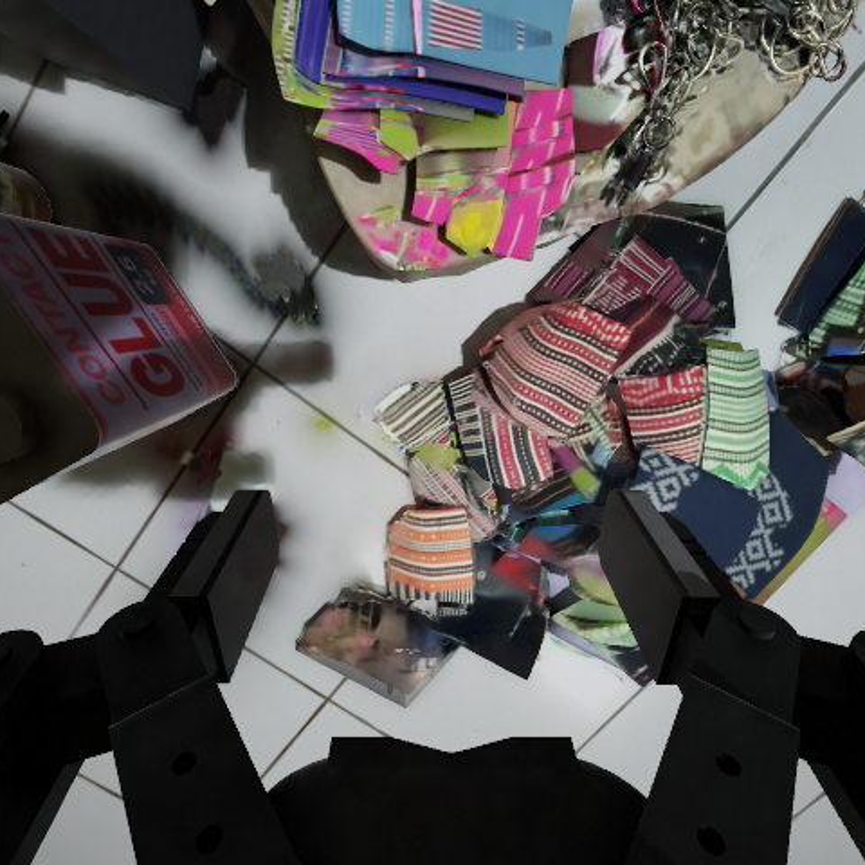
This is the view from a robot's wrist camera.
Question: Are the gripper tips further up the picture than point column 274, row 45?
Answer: no

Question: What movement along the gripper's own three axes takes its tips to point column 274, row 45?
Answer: left by 7.8 cm, up by 13.7 cm, forward by 20.1 cm

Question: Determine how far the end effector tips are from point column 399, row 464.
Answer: roughly 43.4 cm

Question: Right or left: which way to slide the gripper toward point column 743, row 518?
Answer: right

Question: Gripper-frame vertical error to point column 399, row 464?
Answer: down by 20.3 cm

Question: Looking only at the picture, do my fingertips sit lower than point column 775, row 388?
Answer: yes

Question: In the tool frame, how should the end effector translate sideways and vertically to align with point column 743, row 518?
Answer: right by 27.2 cm, down by 18.3 cm

